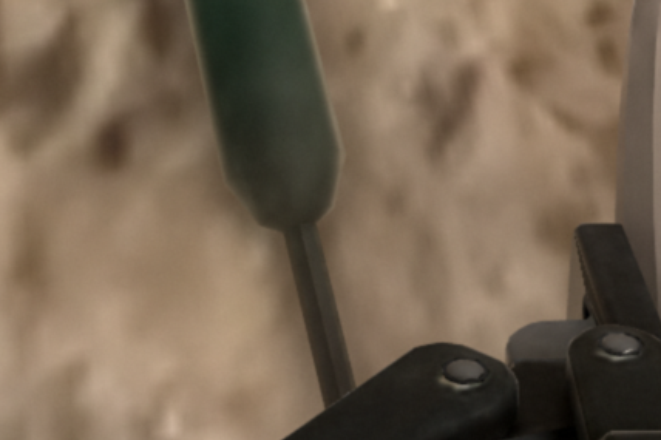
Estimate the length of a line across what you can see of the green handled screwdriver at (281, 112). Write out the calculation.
Physical size ≈ 2.6 cm
Opposite edges: (213, 131), (331, 99)
Size in the image = √((331 - 213)² + (131 - 99)²) = 122 px
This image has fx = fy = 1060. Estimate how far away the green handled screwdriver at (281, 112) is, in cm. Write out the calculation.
Distance from the camera = focal length × physical size / size in the image = 1060 × 2.6 / 122 = 22.6 cm
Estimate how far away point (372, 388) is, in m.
0.110
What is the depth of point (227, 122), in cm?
21.7
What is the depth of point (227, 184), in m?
0.220
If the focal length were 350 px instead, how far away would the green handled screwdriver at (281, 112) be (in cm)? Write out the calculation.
Distance from the camera = focal length × physical size / size in the image = 350 × 2.6 / 122 = 7.5 cm
